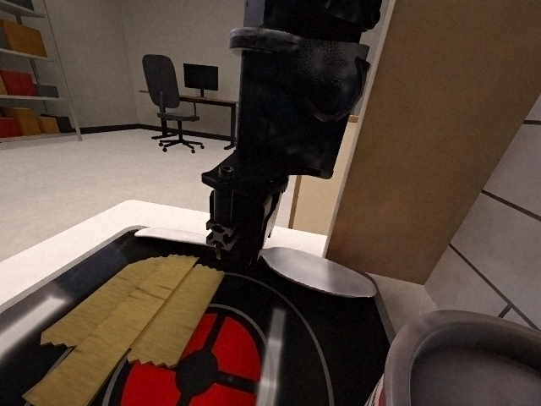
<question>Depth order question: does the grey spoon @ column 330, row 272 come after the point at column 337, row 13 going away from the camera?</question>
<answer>yes</answer>
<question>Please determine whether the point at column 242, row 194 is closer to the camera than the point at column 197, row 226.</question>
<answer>yes</answer>
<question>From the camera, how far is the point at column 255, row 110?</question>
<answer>88mm</answer>
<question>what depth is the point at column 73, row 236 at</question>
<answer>156mm</answer>
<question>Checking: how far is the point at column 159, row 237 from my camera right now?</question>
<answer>141mm</answer>
